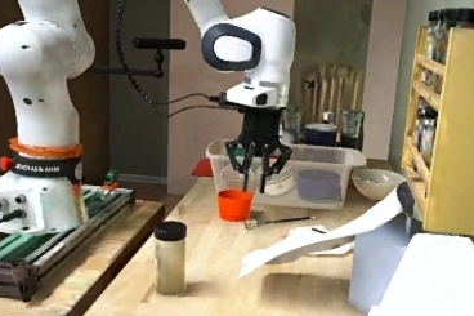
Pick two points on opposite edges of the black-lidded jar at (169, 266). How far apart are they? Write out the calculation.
Actual size: about 4.5 cm
Opposite edges: (154, 266), (185, 266)
Size in pixels = 185 - 154 = 31 px
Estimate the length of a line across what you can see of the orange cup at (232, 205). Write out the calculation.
Actual size: about 6.9 cm
Opposite edges: (218, 205), (251, 205)
Size in pixels = 251 - 218 = 33 px
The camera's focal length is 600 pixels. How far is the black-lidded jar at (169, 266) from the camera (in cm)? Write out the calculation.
Distance from the camera = focal length * actual size / size in pixels = 600 * 4.5 / 31 = 87.1 cm
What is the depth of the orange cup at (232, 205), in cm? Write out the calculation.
Distance from the camera = focal length * actual size / size in pixels = 600 * 6.9 / 33 = 125.5 cm
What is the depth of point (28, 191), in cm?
112.0
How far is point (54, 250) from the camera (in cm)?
105.1
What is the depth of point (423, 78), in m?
0.904
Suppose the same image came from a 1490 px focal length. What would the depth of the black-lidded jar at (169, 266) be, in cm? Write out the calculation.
Distance from the camera = focal length * actual size / size in pixels = 1490 * 4.5 / 31 = 216.3 cm
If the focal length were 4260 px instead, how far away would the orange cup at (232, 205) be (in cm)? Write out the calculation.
Distance from the camera = focal length * actual size / size in pixels = 4260 * 6.9 / 33 = 890.7 cm
